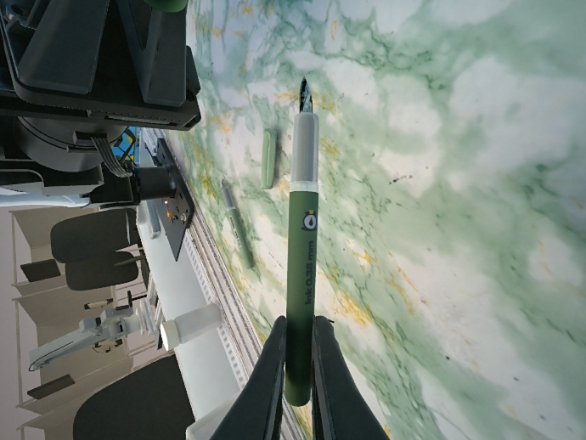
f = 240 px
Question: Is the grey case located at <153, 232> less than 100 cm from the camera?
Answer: Yes

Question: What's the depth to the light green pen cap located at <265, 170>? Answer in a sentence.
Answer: Measured from the camera, the light green pen cap located at <265, 170> is 24.0 cm away.

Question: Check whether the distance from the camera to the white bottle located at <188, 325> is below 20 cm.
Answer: No

